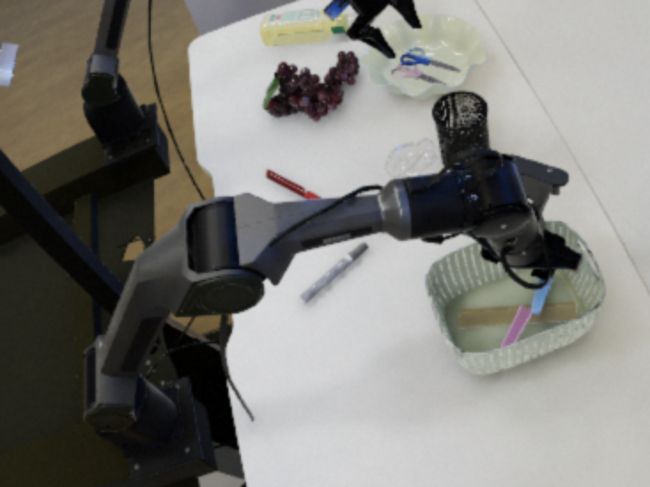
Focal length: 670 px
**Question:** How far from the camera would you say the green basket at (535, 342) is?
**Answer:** Approx. 762 millimetres.

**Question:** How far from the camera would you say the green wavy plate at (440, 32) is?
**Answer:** Approx. 1197 millimetres.

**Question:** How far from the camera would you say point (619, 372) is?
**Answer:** Approx. 787 millimetres.

